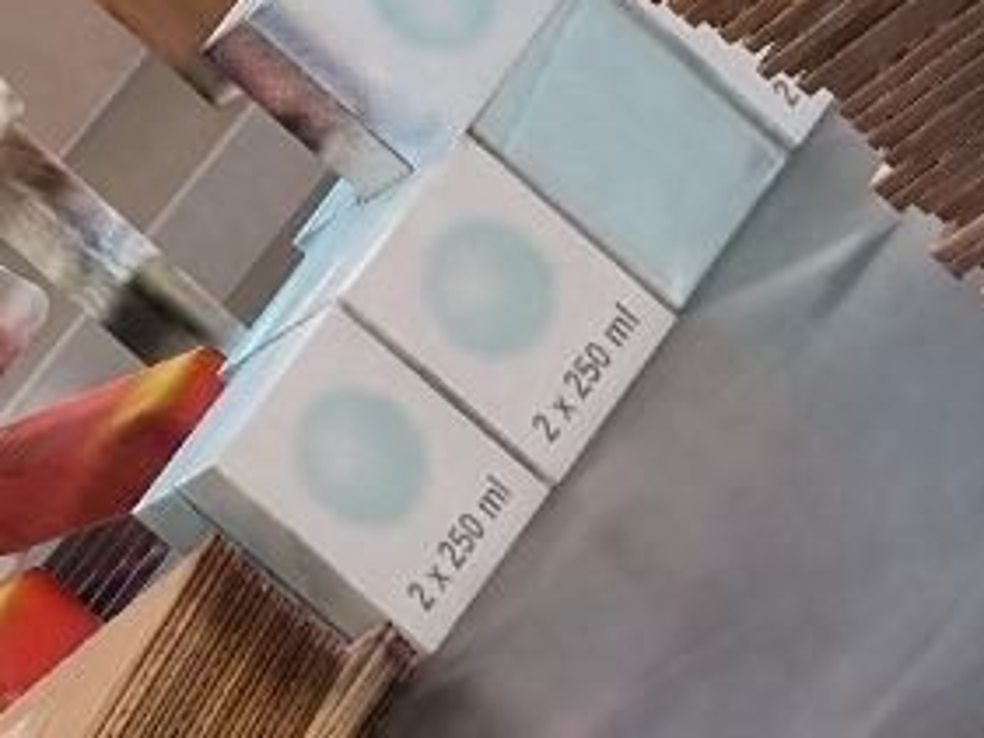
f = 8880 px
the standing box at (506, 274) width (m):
0.18
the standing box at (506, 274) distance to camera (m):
5.27
